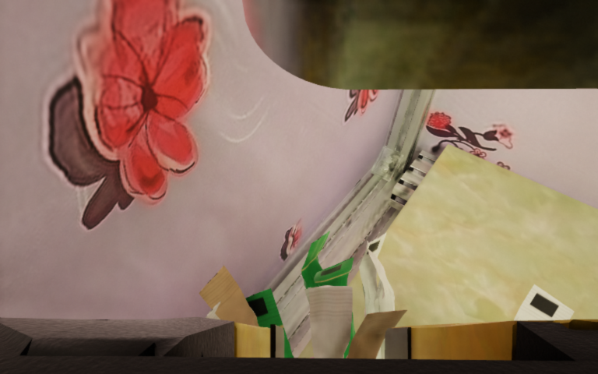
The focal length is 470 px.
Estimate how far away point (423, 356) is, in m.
0.08
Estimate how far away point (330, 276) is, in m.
0.17
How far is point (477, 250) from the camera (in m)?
0.46
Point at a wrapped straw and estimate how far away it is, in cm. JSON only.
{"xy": [330, 331], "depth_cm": 13.2}
